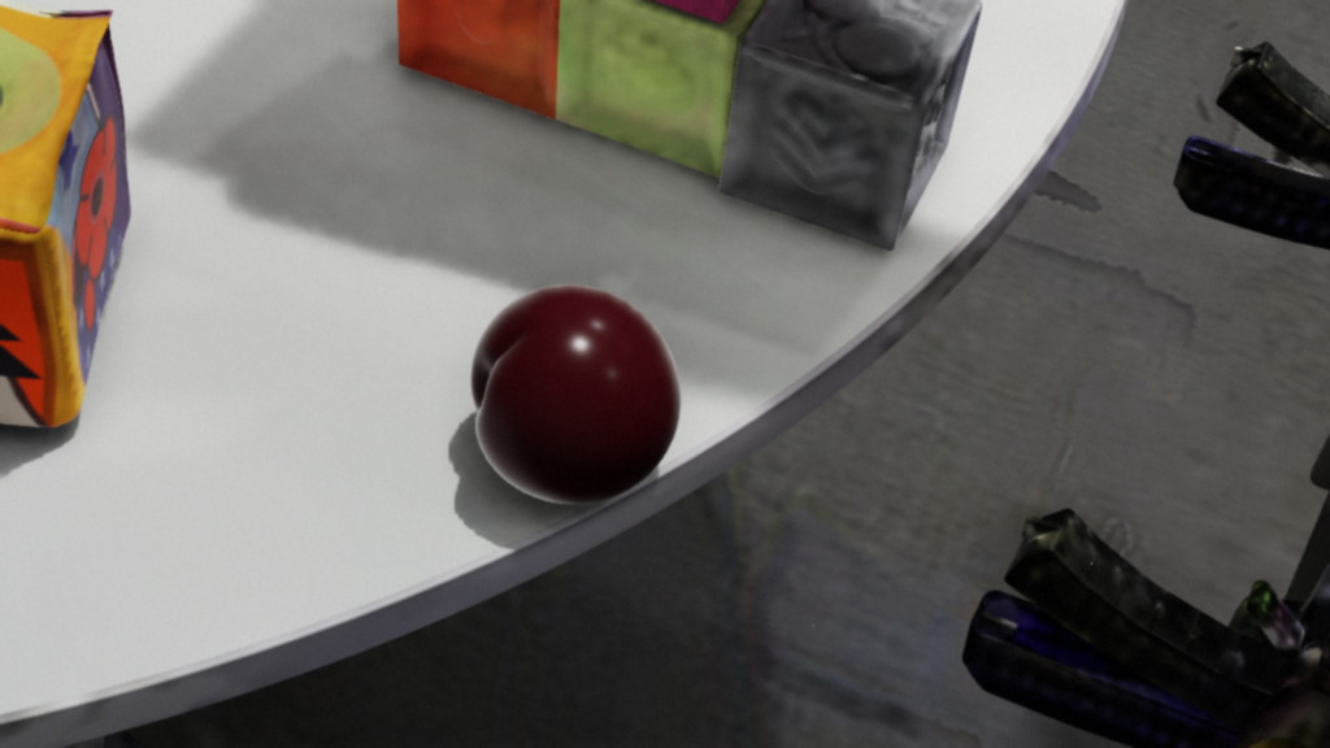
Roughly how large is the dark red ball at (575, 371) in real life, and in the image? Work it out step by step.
True span ≈ 5.3 cm
Edges: (575, 284), (575, 503)
Span in pixels = 503 - 284 = 219 px
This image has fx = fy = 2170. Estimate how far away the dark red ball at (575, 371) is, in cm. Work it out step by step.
Distance from the camera = focal length × true span / span in pixels = 2170 × 5.3 / 219 = 52.5 cm
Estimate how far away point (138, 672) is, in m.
0.494
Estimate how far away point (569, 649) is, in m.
1.416
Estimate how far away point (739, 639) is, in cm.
143.5
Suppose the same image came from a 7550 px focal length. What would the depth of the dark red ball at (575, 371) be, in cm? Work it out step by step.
Distance from the camera = focal length × true span / span in pixels = 7550 × 5.3 / 219 = 182.7 cm
